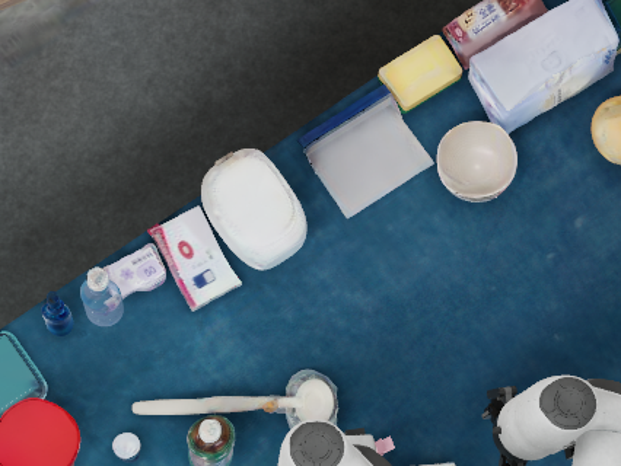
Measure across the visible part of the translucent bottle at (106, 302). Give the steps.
Physical size ≈ 5.7 cm
Edges: (83, 304), (122, 302)
Apparent size = √((122 - 83)² + (304 - 302)²) = 39 px
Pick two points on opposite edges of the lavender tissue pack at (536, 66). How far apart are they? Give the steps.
Physical size ≈ 22.4 cm
Edges: (479, 100), (612, 24)
Apparent size = √((612 - 479)² + (100 - 24)²) = 153 px
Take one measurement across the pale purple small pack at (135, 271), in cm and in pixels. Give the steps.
Physical size ≈ 5.7 cm
Edges: (128, 256), (146, 291)
Apparent size = √((146 - 128)² + (291 - 256)²) = 39 px
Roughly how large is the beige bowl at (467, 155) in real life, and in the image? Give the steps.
Physical size ≈ 11.7 cm
Edges: (437, 159), (517, 159)
Apparent size = 517 - 437 = 80 px
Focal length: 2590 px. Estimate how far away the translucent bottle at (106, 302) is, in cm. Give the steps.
Depth = focal length · physical size / apparent size = 2590 · 5.7 / 39 = 378.5 cm
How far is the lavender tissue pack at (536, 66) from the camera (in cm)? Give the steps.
Depth = focal length · physical size / apparent size = 2590 · 22.4 / 153 = 379.2 cm
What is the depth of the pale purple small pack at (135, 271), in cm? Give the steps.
Depth = focal length · physical size / apparent size = 2590 · 5.7 / 39 = 378.5 cm
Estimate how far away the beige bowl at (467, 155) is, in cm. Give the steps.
Depth = focal length · physical size / apparent size = 2590 · 11.7 / 80 = 378.8 cm
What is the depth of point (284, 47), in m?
4.657
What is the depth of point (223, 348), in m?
3.737
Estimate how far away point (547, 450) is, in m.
3.362
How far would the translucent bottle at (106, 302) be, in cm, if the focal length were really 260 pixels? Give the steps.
Depth = focal length · physical size / apparent size = 260 · 5.7 / 39 = 38.0 cm
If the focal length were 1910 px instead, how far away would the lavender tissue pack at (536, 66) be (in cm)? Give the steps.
Depth = focal length · physical size / apparent size = 1910 · 22.4 / 153 = 279.6 cm
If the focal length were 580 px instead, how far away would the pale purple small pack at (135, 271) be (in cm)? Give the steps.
Depth = focal length · physical size / apparent size = 580 · 5.7 / 39 = 84.8 cm
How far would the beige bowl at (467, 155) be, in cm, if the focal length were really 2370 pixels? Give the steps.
Depth = focal length · physical size / apparent size = 2370 · 11.7 / 80 = 346.6 cm
